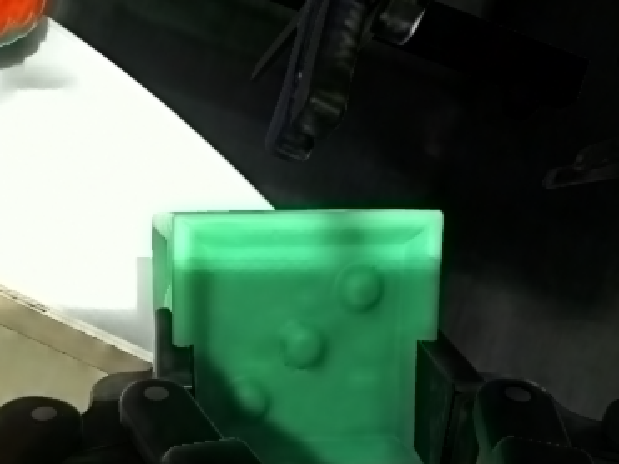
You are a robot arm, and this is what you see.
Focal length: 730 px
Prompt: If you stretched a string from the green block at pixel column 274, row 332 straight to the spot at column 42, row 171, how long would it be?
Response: 16.1 cm.

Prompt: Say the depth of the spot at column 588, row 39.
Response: 119.7 cm.

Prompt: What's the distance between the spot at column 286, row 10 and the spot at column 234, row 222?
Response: 98.6 cm.

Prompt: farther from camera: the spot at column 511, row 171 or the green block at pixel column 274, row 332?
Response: The spot at column 511, row 171.

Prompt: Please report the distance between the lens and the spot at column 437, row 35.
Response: 100.5 cm.

